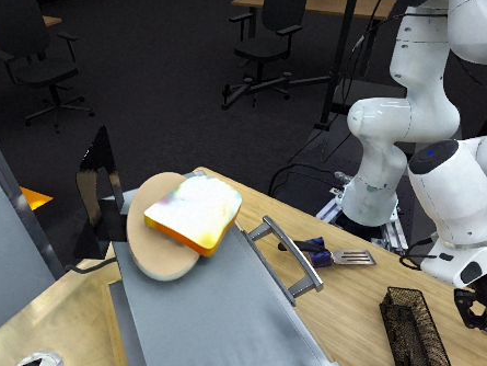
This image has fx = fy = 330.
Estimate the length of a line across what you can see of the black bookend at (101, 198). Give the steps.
Real size ≈ 19.3 cm
Opposite edges: (99, 259), (104, 125)
Size in the image = sqrt((104 - 99)^2 + (259 - 125)^2) = 134 px
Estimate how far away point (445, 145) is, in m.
0.472
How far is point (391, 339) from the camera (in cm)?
59.8
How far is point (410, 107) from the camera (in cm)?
80.6
